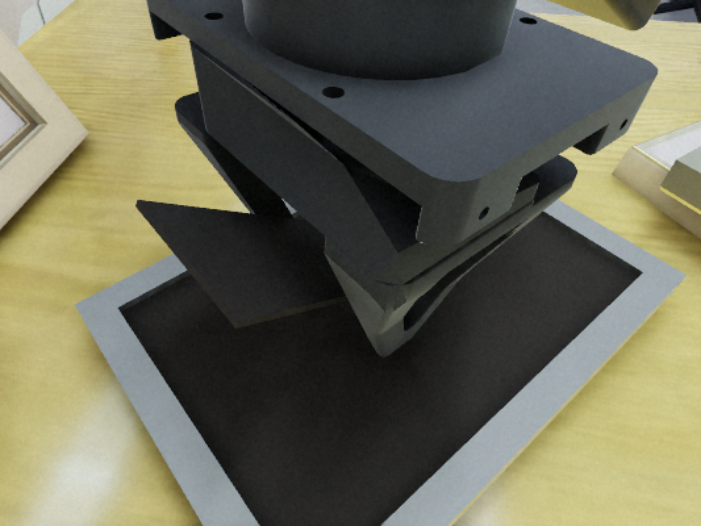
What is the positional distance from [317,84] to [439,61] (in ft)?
0.07

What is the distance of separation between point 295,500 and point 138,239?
0.15 metres

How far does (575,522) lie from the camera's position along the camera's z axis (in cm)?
15.4

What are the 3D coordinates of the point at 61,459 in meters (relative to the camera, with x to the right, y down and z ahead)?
(-0.098, 0.067, 0.167)

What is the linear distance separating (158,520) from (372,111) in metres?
0.14

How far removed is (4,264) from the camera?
225 millimetres

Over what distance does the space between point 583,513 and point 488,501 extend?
1.17 inches

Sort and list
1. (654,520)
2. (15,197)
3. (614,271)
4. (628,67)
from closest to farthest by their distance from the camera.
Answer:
1. (628,67)
2. (654,520)
3. (614,271)
4. (15,197)

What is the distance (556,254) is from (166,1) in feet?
0.56

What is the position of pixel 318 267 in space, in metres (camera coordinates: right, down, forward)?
(-0.009, 0.001, 0.136)

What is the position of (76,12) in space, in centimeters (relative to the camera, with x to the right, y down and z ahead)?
(-23.1, -21.1, 41.3)

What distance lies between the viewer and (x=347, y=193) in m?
0.09

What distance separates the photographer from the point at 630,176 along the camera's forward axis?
0.26 m

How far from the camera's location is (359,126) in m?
0.08

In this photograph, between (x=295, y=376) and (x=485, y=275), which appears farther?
(x=485, y=275)

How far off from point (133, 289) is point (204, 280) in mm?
102

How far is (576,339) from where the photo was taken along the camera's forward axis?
0.581 feet

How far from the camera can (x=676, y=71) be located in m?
0.35

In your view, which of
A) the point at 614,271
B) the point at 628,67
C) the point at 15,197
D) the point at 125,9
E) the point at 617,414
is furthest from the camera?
the point at 125,9

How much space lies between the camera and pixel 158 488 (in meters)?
0.16

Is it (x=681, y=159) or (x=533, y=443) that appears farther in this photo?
(x=681, y=159)

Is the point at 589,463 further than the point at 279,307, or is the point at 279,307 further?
the point at 589,463

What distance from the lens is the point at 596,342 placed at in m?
0.18
